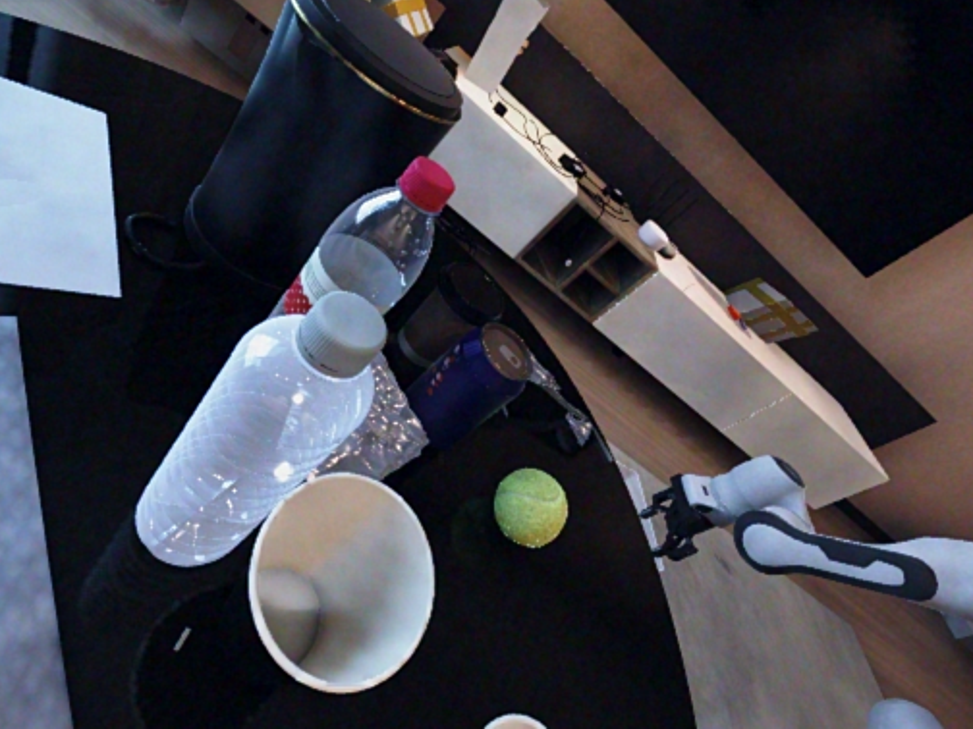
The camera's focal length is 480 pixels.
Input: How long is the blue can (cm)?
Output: 11 cm
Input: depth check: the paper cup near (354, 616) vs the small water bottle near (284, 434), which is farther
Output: the paper cup
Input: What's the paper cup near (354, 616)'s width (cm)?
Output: 9 cm
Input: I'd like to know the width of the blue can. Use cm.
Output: 6 cm
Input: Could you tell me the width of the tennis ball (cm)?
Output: 6 cm
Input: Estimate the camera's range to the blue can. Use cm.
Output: 36 cm
